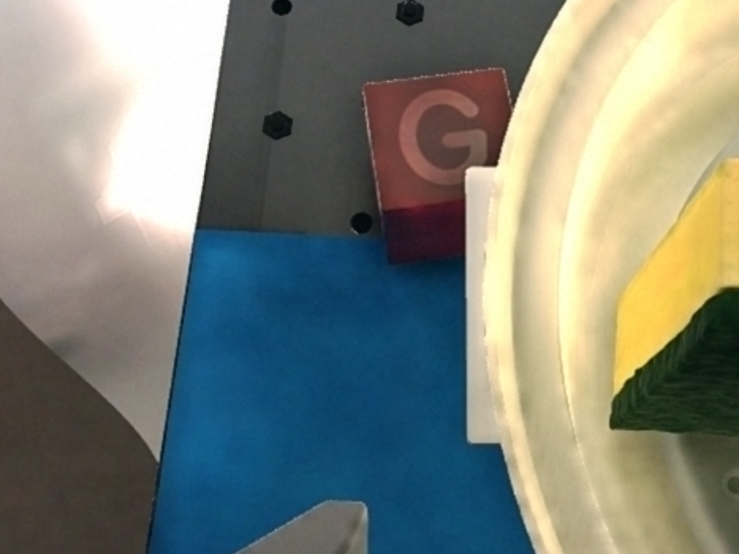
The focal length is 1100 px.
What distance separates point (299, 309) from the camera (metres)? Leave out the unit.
0.244

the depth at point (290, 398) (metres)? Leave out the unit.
0.237

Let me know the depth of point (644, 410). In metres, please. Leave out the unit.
0.197

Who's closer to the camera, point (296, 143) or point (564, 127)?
point (564, 127)

